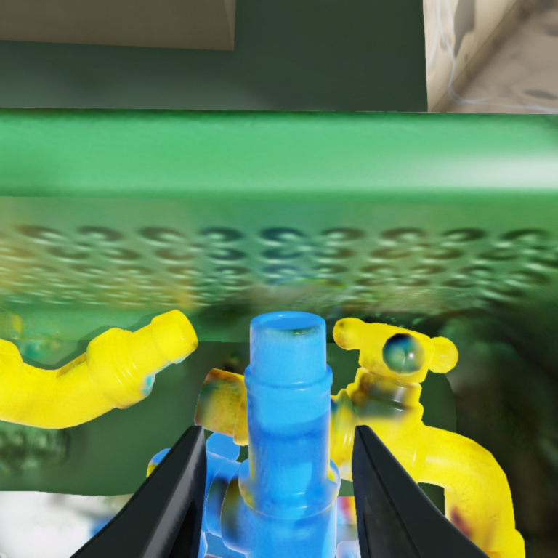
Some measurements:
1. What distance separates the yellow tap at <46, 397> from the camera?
13.5 cm
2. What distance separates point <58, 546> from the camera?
14.4 cm
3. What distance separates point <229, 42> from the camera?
32.2 cm
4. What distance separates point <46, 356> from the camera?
15.2 cm
